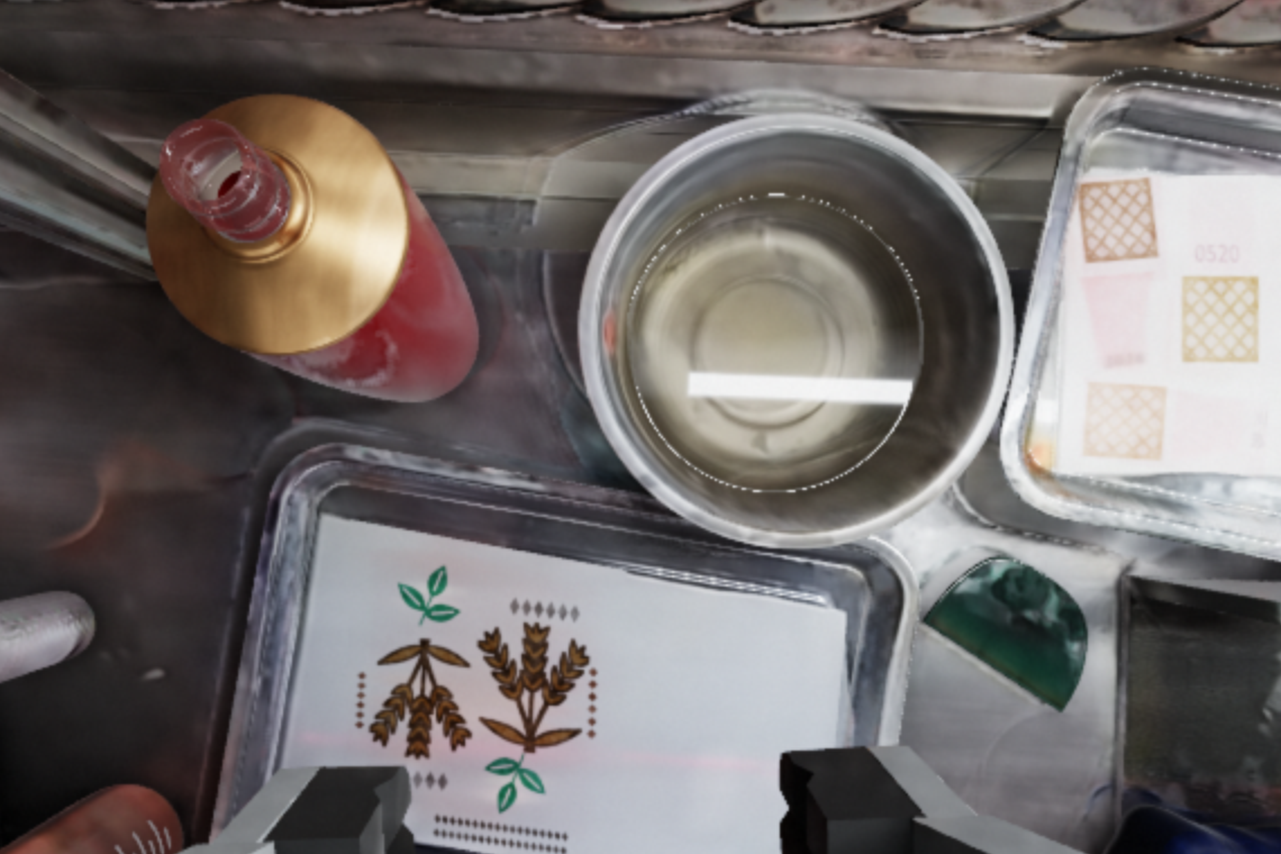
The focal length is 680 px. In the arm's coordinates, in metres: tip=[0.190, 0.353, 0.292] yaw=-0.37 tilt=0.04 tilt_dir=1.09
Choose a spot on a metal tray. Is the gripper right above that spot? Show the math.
Metal tray: at (1120, 104)
Spot straight below the gripper: (592, 529)
Gap right in the image: about 0.261 m
Gap up in the image: about 0.197 m
Image right, in the arm's axes = (cos(yaw), sin(yaw)) = (cos(-0.37), sin(-0.37)) = (0.932, -0.362)
Image up, in the arm's axes = (-sin(yaw), cos(yaw)) = (0.362, 0.932)
Move = gap right * image right + gap up * image up = 0.261 * (0.932, -0.362) + 0.197 * (0.362, 0.932) = (0.315, 0.089) m
Target = tip + move = (0.190, 0.353) + (0.315, 0.089) = (0.505, 0.442) m
Length of the move = sqrt(0.315^2 + 0.089^2) = 0.327 m
Lined up (within 0.02 m)? 0.327 >= 0.02, so no
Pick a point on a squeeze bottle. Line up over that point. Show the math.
Squeeze bottle: at (7, 643)
Spot straight below the gripper: (592, 529)
Gap right in the image: about -0.272 m
Gap up in the image: about -0.035 m
Image right, in the arm's axes = (cos(yaw), sin(yaw)) = (cos(-0.37), sin(-0.37)) = (0.932, -0.362)
Image up, in the arm's axes = (-sin(yaw), cos(yaw)) = (0.362, 0.932)
Move = gap right * image right + gap up * image up = -0.272 * (0.932, -0.362) + (-0.035) * (0.362, 0.932) = (-0.266, 0.066) m
Target = tip + move = (0.190, 0.353) + (-0.266, 0.066) = (-0.076, 0.419) m
Length of the move = sqrt((-0.266)^2 + 0.066^2) = 0.274 m
Lined up to begin with (within 0.02 m)? 0.274 >= 0.02, so no
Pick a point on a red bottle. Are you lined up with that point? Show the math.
Red bottle: at (252, 243)
Spot straight below the gripper: (592, 529)
Gap right in the image: about -0.089 m
Gap up in the image: about 0.104 m
Image right, in the arm's axes = (cos(yaw), sin(yaw)) = (cos(-0.37), sin(-0.37)) = (0.932, -0.362)
Image up, in the arm's axes = (-sin(yaw), cos(yaw)) = (0.362, 0.932)
Move = gap right * image right + gap up * image up = -0.089 * (0.932, -0.362) + 0.104 * (0.362, 0.932) = (-0.045, 0.129) m
Target = tip + move = (0.190, 0.353) + (-0.045, 0.129) = (0.145, 0.482) m
Length of the move = sqrt((-0.045)^2 + 0.129^2) = 0.137 m
Lined up (within 0.02 m)? 0.137 >= 0.02, so no
